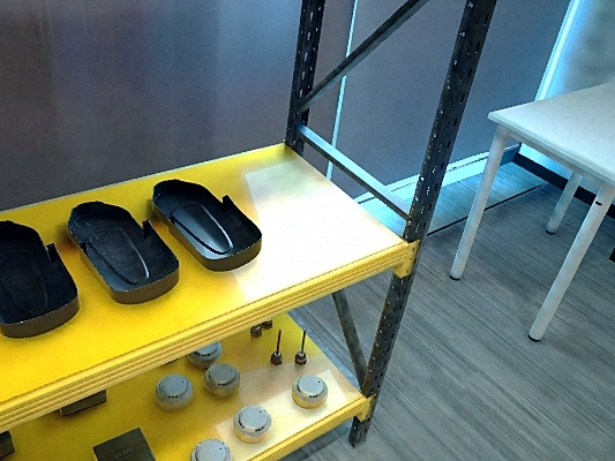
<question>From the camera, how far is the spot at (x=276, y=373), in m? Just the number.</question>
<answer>1.67</answer>
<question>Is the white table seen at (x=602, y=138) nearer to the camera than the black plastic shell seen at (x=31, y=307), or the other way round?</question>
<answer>black plastic shell</answer>
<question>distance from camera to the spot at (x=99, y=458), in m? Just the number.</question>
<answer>1.33</answer>
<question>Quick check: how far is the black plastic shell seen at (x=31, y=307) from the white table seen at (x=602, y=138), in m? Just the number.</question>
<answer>1.76</answer>
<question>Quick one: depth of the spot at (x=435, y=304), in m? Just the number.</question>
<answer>2.32</answer>
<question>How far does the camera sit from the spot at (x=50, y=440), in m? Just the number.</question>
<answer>1.42</answer>
